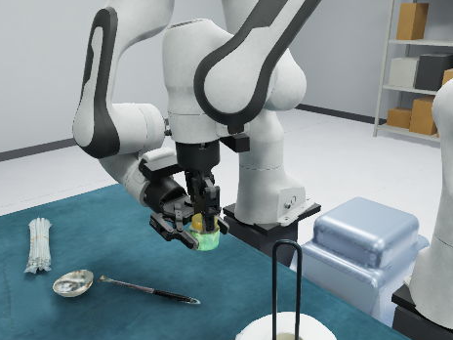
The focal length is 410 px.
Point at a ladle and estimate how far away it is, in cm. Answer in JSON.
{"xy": [85, 277], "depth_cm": 80.2}
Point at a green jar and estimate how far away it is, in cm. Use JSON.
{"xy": [206, 239], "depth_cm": 74.5}
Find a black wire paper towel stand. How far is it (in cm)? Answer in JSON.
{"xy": [274, 312], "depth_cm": 49.4}
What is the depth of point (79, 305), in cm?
74.9
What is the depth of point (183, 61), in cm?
59.3
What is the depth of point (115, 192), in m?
1.211
